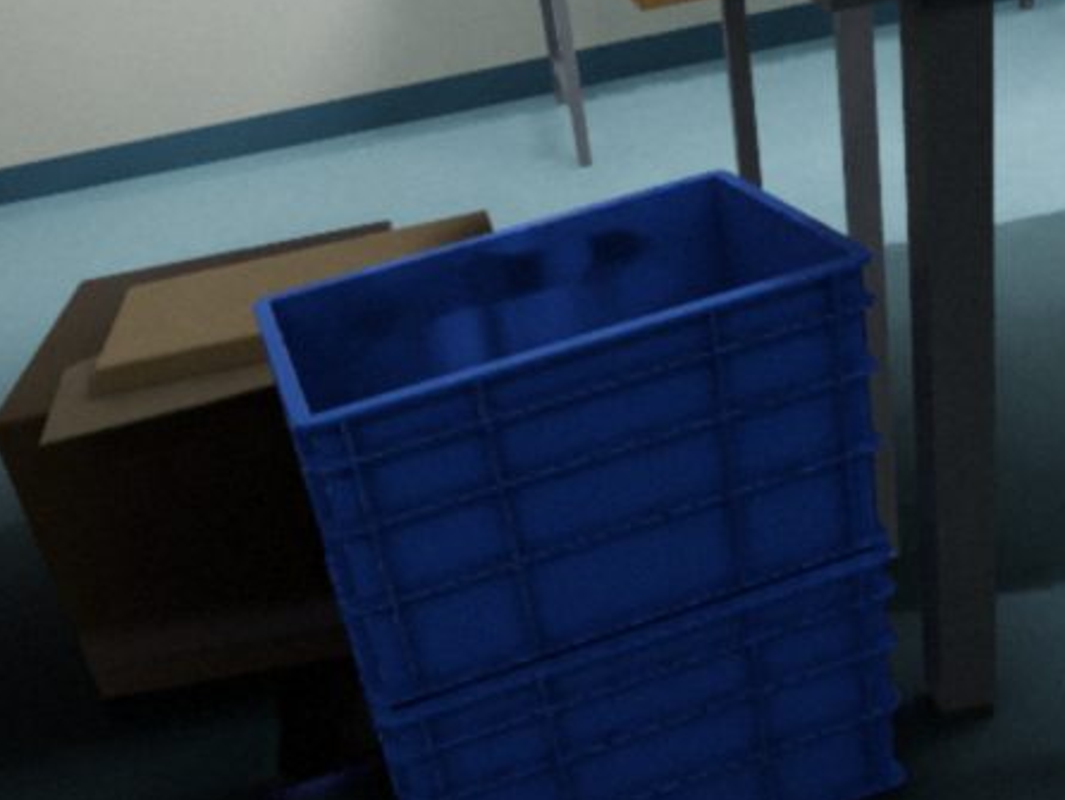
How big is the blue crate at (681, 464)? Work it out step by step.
Real span ≈ 48.0 cm
Edges: (313, 505), (866, 340)
Span in pixels = √((866 - 313)² + (505 - 340)²) = 577 px
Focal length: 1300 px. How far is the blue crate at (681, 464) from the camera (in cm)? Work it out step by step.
Distance = focal length · real span / span in pixels = 1300 · 48.0 / 577 = 108.1 cm
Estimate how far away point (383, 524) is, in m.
1.029
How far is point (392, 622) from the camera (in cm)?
108.5
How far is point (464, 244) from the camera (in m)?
1.256
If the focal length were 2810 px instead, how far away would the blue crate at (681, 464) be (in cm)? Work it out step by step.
Distance = focal length · real span / span in pixels = 2810 · 48.0 / 577 = 233.8 cm
